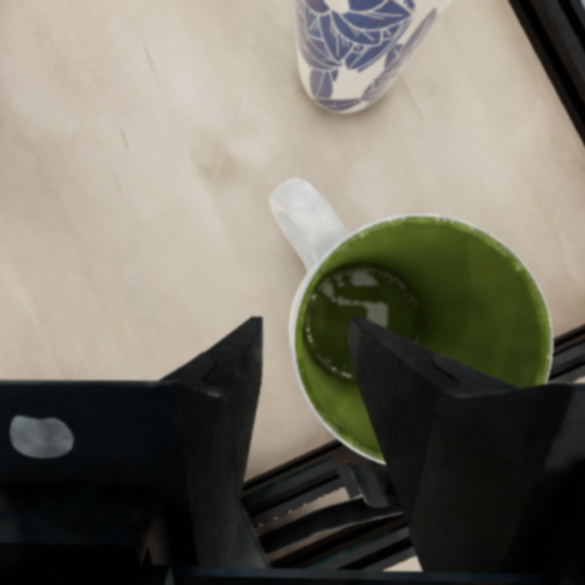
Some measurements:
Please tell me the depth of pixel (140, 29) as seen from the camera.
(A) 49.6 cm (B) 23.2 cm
B
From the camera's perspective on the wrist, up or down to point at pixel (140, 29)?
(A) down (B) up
B
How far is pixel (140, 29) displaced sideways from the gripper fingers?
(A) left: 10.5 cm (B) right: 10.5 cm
A
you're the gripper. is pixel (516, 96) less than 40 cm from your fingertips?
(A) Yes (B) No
A
